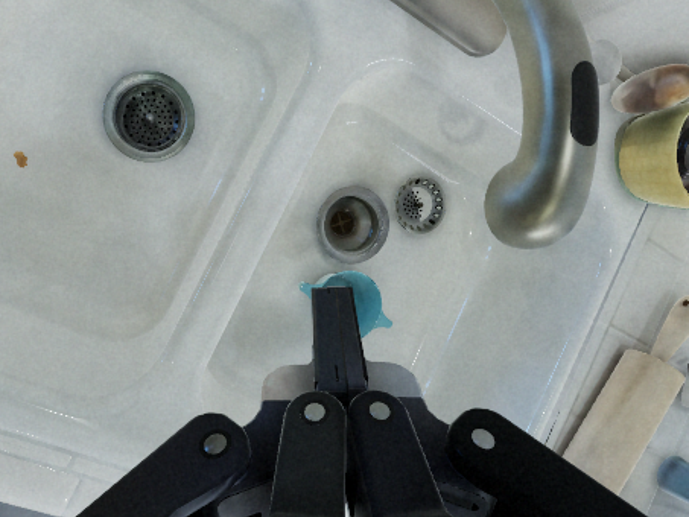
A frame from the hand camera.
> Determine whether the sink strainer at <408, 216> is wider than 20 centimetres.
no
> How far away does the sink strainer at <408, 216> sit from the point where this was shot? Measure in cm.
approximately 64.1 centimetres
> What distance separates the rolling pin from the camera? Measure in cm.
approximately 45.0 centimetres
